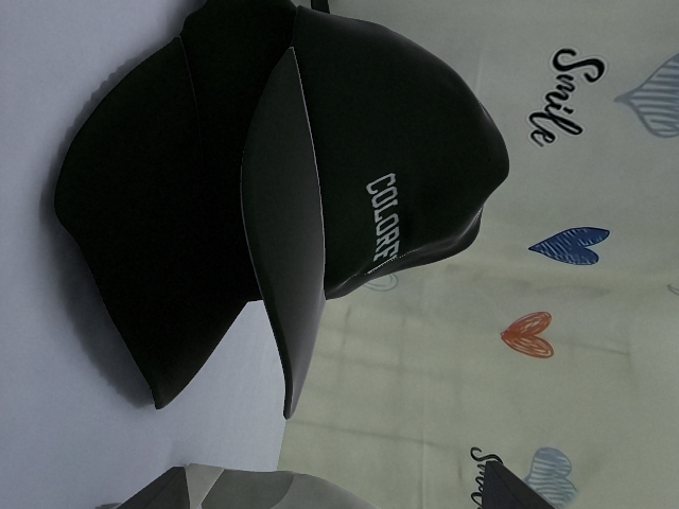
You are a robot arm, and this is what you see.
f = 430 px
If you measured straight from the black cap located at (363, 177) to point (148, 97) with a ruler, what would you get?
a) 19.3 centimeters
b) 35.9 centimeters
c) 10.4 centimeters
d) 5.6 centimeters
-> c
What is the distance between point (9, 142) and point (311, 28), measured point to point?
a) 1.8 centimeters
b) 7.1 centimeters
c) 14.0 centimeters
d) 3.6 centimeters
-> c
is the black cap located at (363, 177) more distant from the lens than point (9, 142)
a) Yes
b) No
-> a
